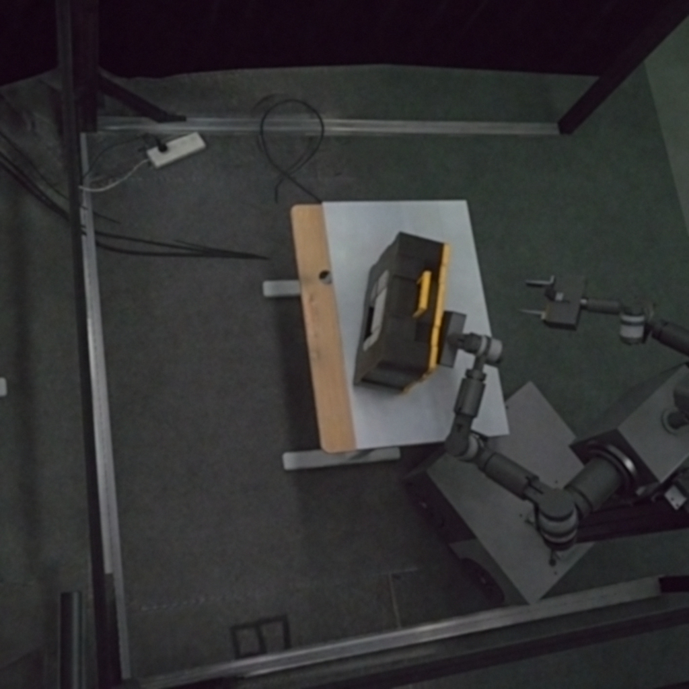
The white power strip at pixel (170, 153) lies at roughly 11.0 feet from the camera.
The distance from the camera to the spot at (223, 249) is 10.9 feet.
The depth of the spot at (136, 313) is 10.4 feet.
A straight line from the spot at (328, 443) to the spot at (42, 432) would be 3.5 feet long.
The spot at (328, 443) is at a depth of 8.5 feet.
